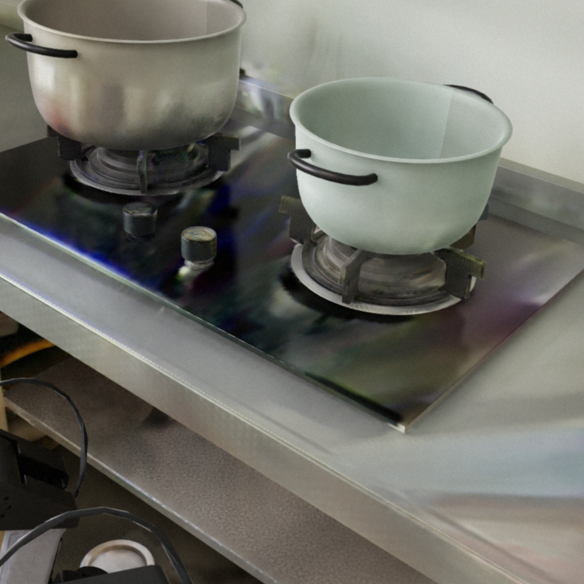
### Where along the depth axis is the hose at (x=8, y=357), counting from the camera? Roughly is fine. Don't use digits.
fifty-four inches

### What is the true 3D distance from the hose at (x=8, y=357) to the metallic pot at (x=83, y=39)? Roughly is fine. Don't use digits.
twenty-three inches

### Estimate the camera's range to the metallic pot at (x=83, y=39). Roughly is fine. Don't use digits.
forty inches

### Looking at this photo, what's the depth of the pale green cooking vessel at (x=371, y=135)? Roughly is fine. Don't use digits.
forty-one inches

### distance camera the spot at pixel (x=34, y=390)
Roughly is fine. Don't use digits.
fifty-four inches

